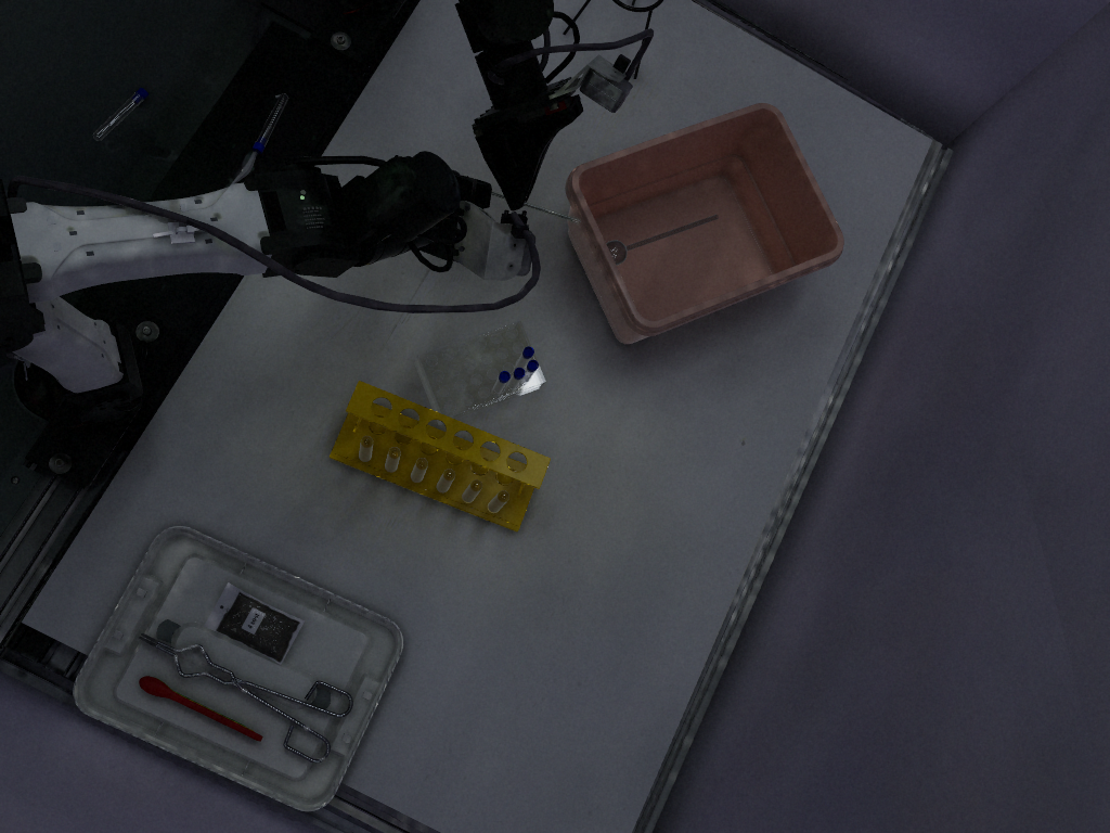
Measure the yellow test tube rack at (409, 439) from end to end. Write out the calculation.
Real span: about 23.5 cm
Edge pixels: (345, 419), (532, 495)
Span in the image = sqrt((532 - 345)^2 + (495 - 419)^2) = 202 px
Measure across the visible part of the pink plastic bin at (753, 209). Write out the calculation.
Real span: about 29.5 cm
Edge pixels: (582, 264), (811, 172)
Span in the image = sqrt((811 - 582)^2 + (264 - 172)^2) = 247 px
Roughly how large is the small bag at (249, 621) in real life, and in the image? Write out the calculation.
Real span: about 9.3 cm
Edge pixels: (215, 604), (292, 643)
Span in the image = sqrt((292 - 215)^2 + (643 - 604)^2) = 86 px
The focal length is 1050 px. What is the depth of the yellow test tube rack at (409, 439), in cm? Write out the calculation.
Distance = focal length * real span / span in the image = 1050 * 23.5 / 202 = 122.2 cm
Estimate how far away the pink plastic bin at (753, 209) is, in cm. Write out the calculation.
Distance = focal length * real span / span in the image = 1050 * 29.5 / 247 = 125.4 cm
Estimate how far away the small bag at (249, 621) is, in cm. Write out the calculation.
Distance = focal length * real span / span in the image = 1050 * 9.3 / 86 = 113.5 cm
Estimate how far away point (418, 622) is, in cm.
119.2
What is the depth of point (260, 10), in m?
1.31
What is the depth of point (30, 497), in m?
1.15
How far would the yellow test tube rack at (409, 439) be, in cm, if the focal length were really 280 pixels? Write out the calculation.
Distance = focal length * real span / span in the image = 280 * 23.5 / 202 = 32.6 cm
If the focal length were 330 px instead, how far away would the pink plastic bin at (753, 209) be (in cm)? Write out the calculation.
Distance = focal length * real span / span in the image = 330 * 29.5 / 247 = 39.4 cm
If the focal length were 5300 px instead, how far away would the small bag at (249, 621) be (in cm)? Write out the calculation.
Distance = focal length * real span / span in the image = 5300 * 9.3 / 86 = 573.1 cm
